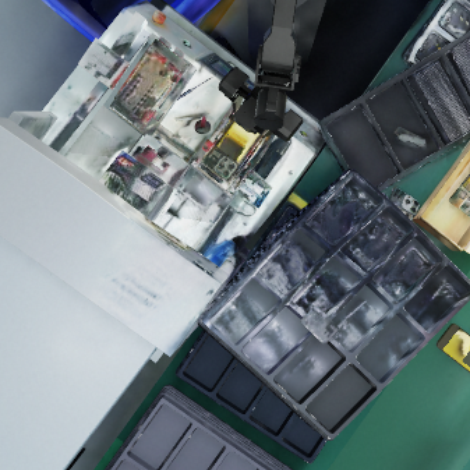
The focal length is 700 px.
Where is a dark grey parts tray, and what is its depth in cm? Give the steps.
Location: (367, 152)
Opposite edges: (399, 72), (446, 151)
Apparent span = sqrt((446 - 399)**2 + (151 - 72)**2) = 92 px
True span ~ 20.9 cm
Distance = focal length * true span / apparent span = 700 * 20.9 / 92 = 159.0 cm
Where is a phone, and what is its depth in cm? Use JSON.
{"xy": [232, 138], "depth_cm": 155.0}
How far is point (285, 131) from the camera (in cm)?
144.8
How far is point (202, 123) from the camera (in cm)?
159.7
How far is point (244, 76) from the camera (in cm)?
145.7
